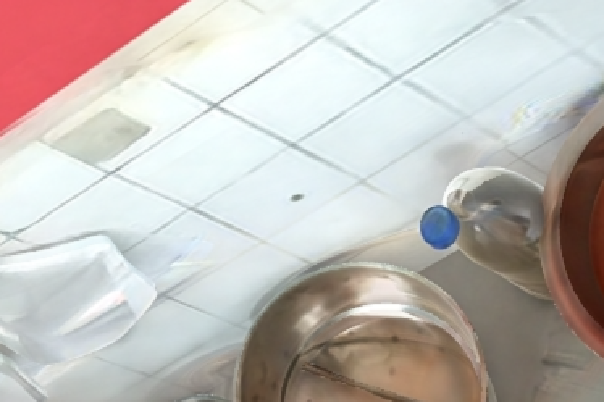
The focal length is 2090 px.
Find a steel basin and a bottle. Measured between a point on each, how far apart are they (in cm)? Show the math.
Steel basin: pixel (391, 310), depth ≈ 189.4 cm
Bottle: pixel (480, 225), depth ≈ 174.8 cm
Difference in the image plane ≈ 10.2 cm
Depth difference = 189.4 − 174.8 = 14.6 cm
Distance = √(difference in the image plane² + depth difference²) = √(10.2² + 14.6²) = 17.8 cm
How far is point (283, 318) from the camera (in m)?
1.928
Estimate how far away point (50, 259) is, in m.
1.766
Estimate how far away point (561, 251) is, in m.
1.747
